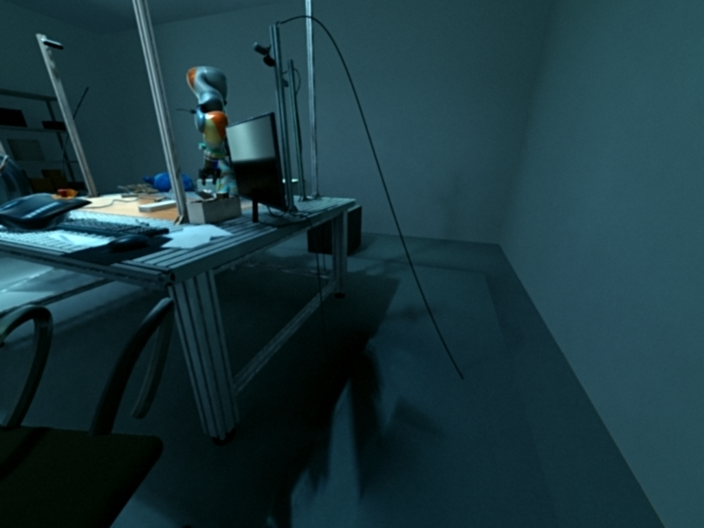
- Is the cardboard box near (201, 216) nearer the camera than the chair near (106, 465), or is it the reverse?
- The nearer one is the chair.
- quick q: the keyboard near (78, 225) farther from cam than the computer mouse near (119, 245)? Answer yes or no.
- yes
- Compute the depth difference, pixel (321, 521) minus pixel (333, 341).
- Around -815 mm, I think.
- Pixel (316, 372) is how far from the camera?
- Roughly 1389 mm.
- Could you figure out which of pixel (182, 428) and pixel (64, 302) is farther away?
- That's pixel (64, 302).
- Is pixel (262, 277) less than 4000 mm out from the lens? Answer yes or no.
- yes
